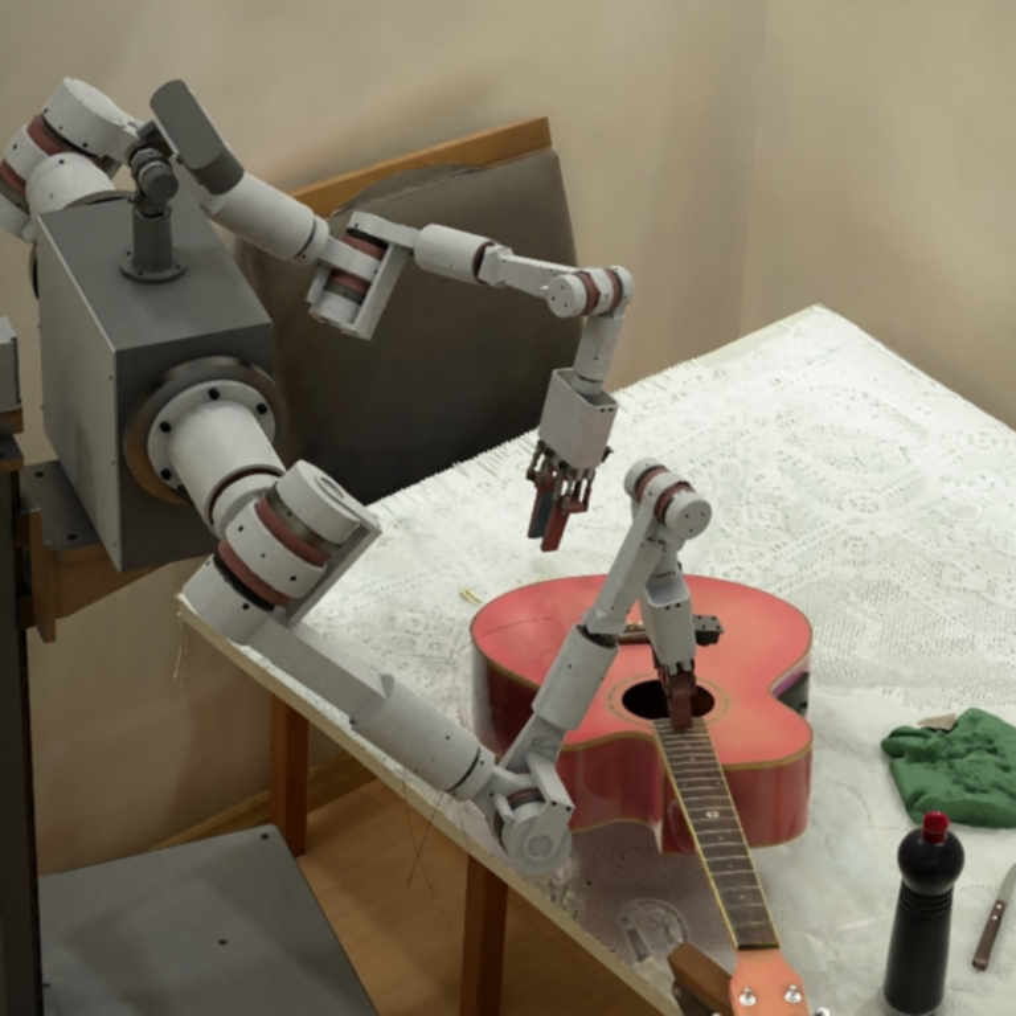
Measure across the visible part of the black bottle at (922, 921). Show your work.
Actual size ≈ 5.8 cm
Opposite edges: (894, 918), (950, 925)
Size in the image = √((950 - 894)² + (925 - 918)²) = 56 px
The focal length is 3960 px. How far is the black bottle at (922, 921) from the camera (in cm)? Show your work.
Depth = focal length · actual size / size in the image = 3960 · 5.8 / 56 = 410.1 cm
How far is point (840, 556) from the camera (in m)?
4.771
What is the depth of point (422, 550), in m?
4.727
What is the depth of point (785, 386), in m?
5.057
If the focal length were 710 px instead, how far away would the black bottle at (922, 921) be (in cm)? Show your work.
Depth = focal length · actual size / size in the image = 710 · 5.8 / 56 = 73.5 cm
